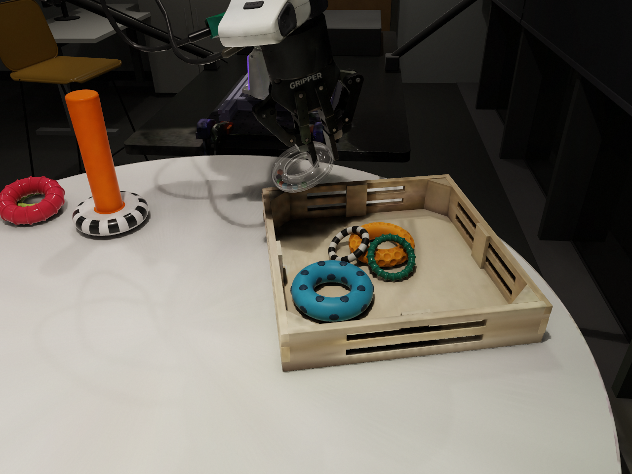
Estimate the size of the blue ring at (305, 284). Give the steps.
True size ≈ 9.7 cm
Edge pixels: (290, 290), (374, 290)
Size in the image = 374 − 290 = 84 px
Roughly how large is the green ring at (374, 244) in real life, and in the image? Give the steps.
True size ≈ 6.1 cm
Edge pixels: (373, 241), (409, 273)
Size in the image = √((409 − 373)² + (273 − 241)²) = 48 px
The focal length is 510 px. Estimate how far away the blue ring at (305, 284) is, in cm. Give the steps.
Distance = focal length × true size ÷ size in the image = 510 × 9.7 ÷ 84 = 58.9 cm
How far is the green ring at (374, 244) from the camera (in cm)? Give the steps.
Distance = focal length × true size ÷ size in the image = 510 × 6.1 ÷ 48 = 64.8 cm
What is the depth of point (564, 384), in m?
0.51
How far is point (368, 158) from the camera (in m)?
1.04
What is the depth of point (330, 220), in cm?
76.4
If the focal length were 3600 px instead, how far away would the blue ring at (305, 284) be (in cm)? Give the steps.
Distance = focal length × true size ÷ size in the image = 3600 × 9.7 ÷ 84 = 415.7 cm
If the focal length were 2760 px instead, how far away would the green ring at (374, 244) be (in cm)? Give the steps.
Distance = focal length × true size ÷ size in the image = 2760 × 6.1 ÷ 48 = 350.8 cm
